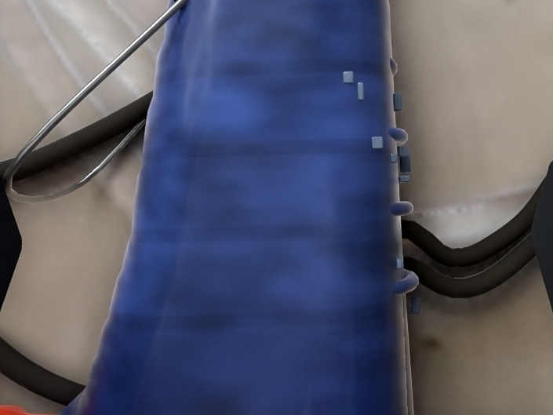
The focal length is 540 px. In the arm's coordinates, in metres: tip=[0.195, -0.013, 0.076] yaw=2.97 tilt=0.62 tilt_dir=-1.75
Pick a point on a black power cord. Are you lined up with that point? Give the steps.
Black power cord: at (128, 115)
Going straight down, the gripper lands at: (278, 202)
Gap right in the image ≈ -0.029 m
Gap up in the image ≈ 0.017 m
Image right, in the arm's axes = (cos(yaw), sin(yaw)) = (cos(2.97), sin(2.97)) = (-0.985, 0.171)
Image up, in the arm's axes = (-sin(yaw), cos(yaw)) = (-0.171, -0.985)
Move = gap right × image right + gap up × image up = -0.029 × (-0.985, 0.171) + 0.017 × (-0.171, -0.985) = (0.026, -0.022) m
New position = tip + move = (0.195, -0.013) + (0.026, -0.022) = (0.221, -0.035) m
Length of the move = √(0.026² + (-0.022)²) = 0.034 m
Lined up (within 0.02 m)? 0.034 ≥ 0.02, so no
